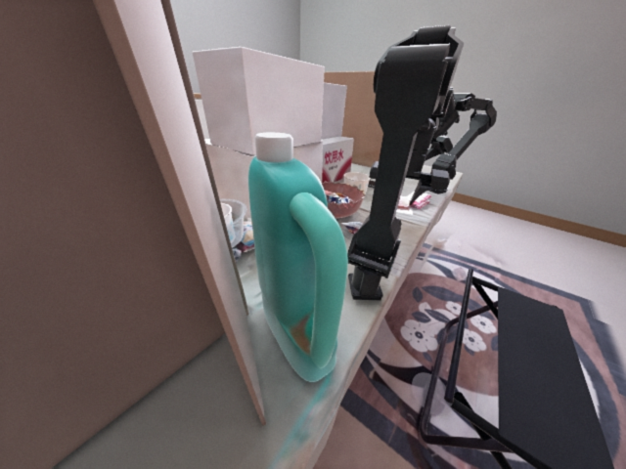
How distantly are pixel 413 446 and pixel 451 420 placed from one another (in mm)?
160

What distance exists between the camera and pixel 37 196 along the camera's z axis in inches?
6.07

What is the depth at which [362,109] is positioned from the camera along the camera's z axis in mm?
1224

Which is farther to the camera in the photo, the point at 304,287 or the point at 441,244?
the point at 441,244

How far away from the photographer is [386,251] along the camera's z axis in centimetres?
39.0

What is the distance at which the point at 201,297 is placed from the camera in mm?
299

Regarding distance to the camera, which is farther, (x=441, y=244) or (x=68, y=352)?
(x=441, y=244)

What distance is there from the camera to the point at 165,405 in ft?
0.931

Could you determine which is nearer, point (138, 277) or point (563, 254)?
point (138, 277)

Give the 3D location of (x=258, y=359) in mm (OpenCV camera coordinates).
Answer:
(-86, 197, 338)

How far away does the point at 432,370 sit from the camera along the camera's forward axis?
0.810 metres

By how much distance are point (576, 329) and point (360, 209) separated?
118.6cm

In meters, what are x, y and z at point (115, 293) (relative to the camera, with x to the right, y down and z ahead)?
(-0.199, 0.060, 0.216)

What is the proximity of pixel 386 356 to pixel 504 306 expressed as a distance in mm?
440

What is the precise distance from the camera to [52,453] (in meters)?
0.226

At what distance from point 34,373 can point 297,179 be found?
29.4 centimetres

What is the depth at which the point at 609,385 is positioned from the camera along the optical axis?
2.611ft
